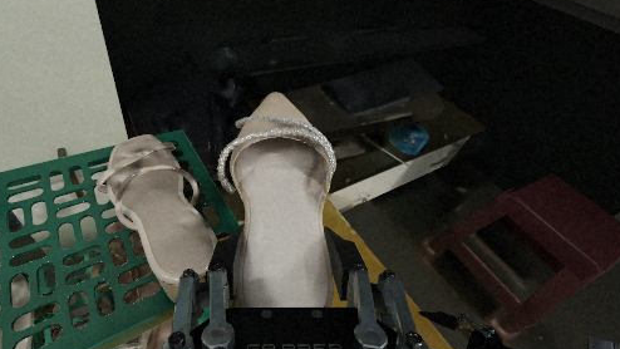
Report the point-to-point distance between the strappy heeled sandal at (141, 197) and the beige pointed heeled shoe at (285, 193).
Approximately 177 mm

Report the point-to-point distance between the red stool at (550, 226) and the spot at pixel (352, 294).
Approximately 1257 mm

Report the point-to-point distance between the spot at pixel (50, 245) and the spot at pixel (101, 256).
Approximately 52 mm

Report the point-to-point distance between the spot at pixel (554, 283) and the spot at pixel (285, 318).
Approximately 1359 mm

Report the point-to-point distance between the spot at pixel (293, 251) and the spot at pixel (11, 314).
Approximately 258 mm

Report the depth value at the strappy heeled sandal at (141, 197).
Approximately 304 mm

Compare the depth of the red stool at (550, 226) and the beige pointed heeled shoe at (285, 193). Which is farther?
The red stool

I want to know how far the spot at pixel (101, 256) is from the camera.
Approximately 275 mm

